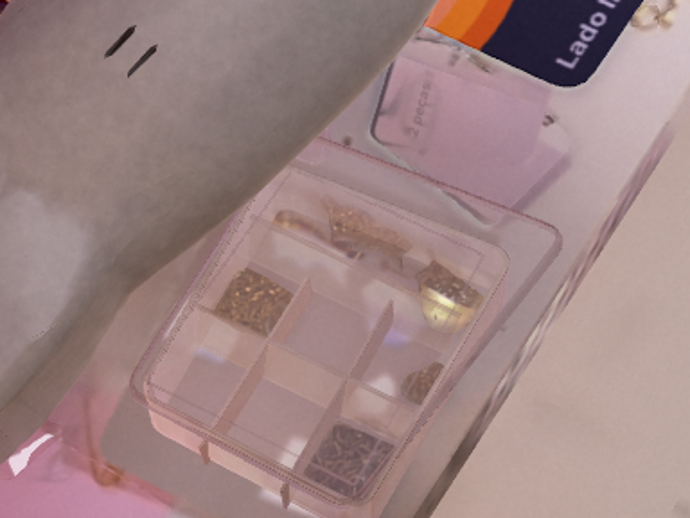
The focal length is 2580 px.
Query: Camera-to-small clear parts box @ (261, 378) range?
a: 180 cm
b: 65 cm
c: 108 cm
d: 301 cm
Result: c
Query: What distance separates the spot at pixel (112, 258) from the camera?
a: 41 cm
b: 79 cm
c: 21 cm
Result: b
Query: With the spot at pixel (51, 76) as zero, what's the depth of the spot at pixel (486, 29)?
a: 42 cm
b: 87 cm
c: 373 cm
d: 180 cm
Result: a
